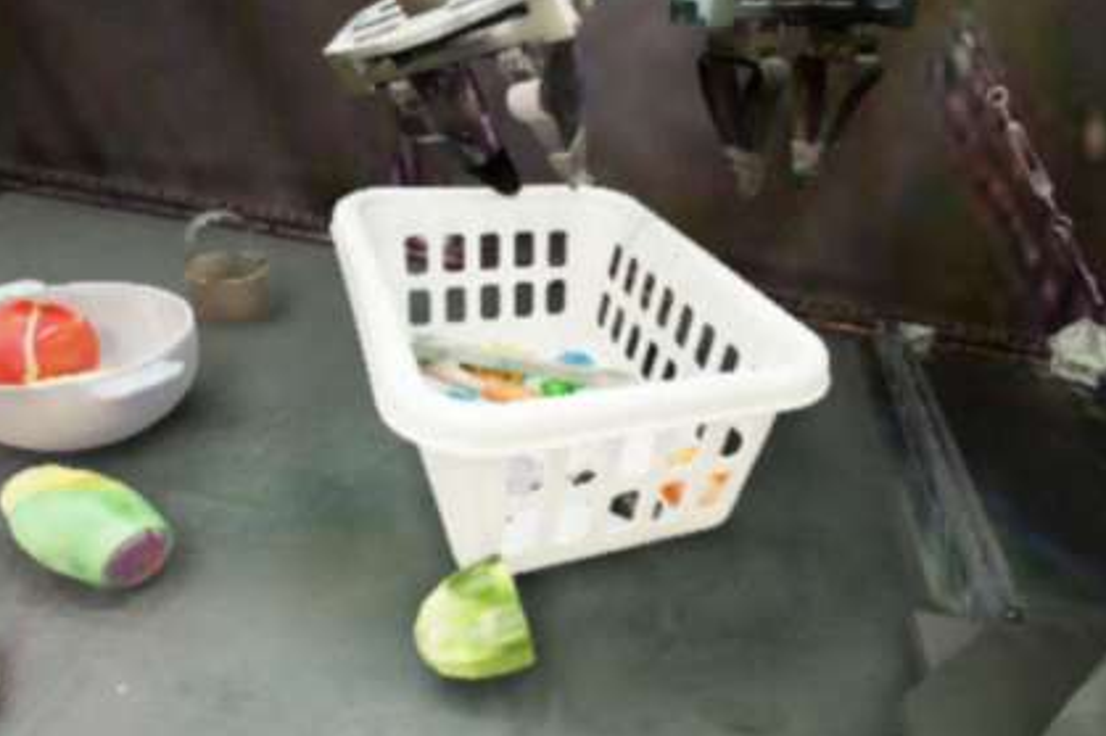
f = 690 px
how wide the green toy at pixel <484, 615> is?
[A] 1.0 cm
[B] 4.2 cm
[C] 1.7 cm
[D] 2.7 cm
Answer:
B
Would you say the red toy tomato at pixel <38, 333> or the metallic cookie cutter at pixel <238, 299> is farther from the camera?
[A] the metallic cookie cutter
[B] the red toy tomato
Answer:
A
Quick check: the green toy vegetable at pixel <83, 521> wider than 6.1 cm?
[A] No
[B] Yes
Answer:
A
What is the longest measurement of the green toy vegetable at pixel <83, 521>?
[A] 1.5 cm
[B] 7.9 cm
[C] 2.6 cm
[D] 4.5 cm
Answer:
B
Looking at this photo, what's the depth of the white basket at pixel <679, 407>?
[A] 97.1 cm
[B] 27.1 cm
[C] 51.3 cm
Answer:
B
